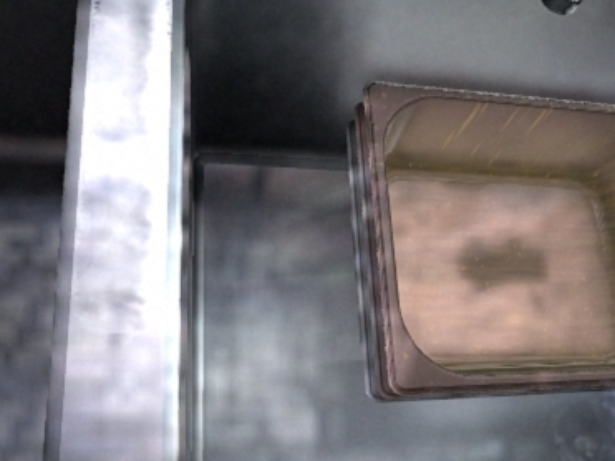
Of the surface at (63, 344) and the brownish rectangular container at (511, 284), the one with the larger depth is the brownish rectangular container at (511, 284).
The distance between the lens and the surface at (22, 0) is 41 centimetres.
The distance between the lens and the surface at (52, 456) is 24 centimetres.
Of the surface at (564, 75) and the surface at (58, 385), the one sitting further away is the surface at (564, 75).
